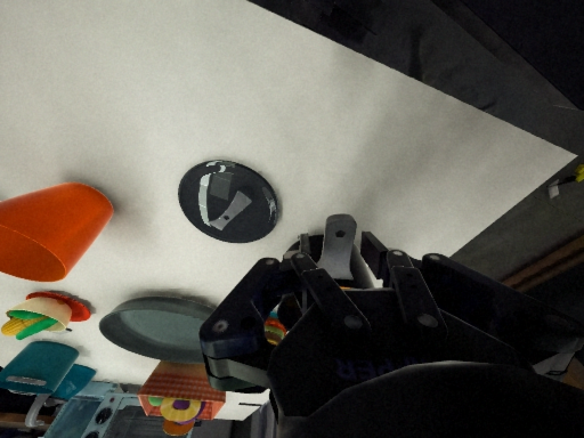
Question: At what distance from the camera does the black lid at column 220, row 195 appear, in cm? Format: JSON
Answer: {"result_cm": 20.4}

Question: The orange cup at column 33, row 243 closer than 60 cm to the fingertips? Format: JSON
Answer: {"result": true}

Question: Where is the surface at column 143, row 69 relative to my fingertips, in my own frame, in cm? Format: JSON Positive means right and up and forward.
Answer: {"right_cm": -14.8, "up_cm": 13.2, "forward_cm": 2.2}

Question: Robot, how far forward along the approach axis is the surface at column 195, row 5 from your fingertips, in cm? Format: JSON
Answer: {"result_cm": 1.0}

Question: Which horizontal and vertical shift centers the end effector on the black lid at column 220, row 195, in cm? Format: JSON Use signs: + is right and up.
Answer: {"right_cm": -11.0, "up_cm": 3.0}

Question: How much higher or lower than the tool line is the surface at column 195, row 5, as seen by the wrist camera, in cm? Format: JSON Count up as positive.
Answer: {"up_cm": 16.3}

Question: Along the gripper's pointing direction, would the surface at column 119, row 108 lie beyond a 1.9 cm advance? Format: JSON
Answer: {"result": true}

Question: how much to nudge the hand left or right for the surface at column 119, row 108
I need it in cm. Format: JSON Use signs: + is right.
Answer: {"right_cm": -18.2}

